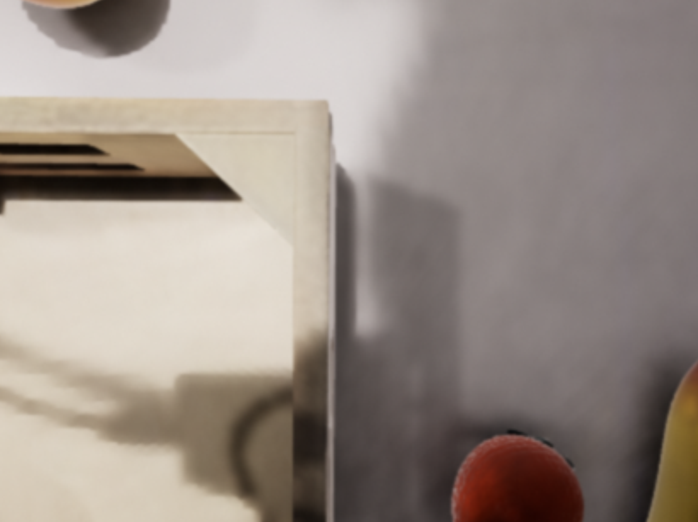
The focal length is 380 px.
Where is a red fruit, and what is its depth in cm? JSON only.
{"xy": [518, 514], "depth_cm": 10.9}
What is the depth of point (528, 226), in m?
0.146
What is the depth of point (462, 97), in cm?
14.4
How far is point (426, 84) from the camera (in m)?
0.144
